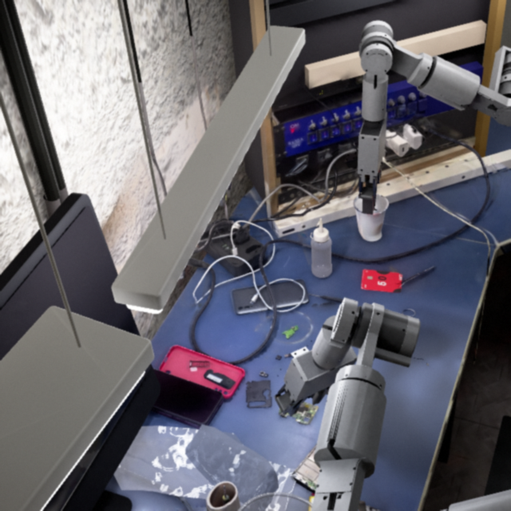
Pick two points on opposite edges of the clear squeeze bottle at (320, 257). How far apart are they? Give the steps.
Physical size ≈ 4.2 cm
Opposite edges: (311, 257), (331, 257)
Apparent size = 331 - 311 = 20 px
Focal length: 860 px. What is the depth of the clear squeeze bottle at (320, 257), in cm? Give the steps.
Depth = focal length * physical size / apparent size = 860 * 4.2 / 20 = 180.6 cm
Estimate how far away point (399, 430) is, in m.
1.536
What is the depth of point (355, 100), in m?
1.846
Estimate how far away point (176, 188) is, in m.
1.134
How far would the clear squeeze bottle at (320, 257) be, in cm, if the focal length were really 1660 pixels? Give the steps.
Depth = focal length * physical size / apparent size = 1660 * 4.2 / 20 = 348.6 cm
